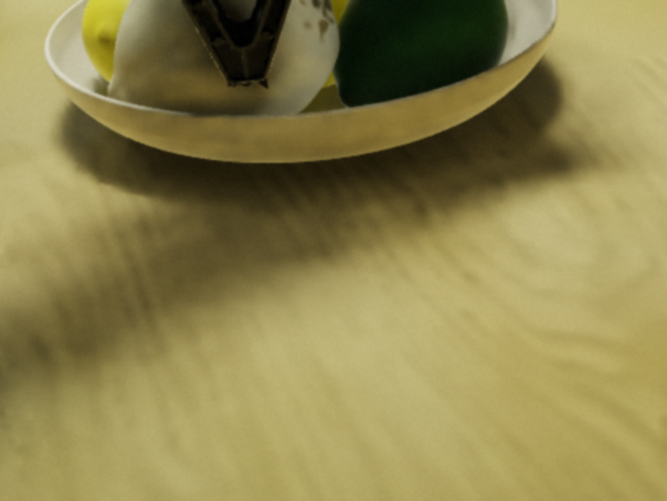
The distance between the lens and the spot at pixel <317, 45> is 26 inches.
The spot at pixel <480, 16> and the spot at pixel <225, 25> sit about 4 inches from each other.
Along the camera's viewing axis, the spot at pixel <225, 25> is 25 inches out.
